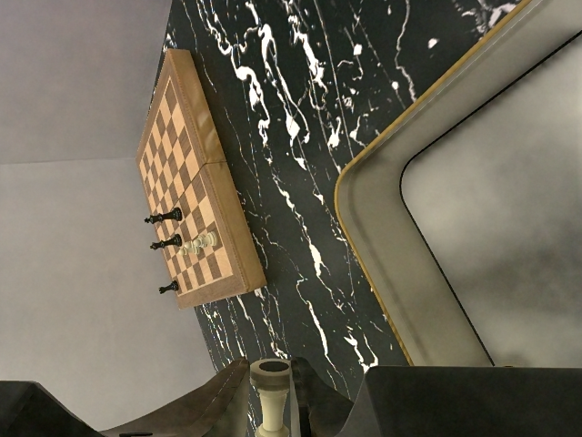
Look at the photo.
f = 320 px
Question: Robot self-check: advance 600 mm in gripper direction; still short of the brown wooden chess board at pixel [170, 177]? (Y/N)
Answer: N

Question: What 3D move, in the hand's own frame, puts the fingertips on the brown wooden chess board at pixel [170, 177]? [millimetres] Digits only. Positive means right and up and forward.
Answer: -159, -69, 331

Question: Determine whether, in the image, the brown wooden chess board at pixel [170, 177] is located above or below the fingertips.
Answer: above

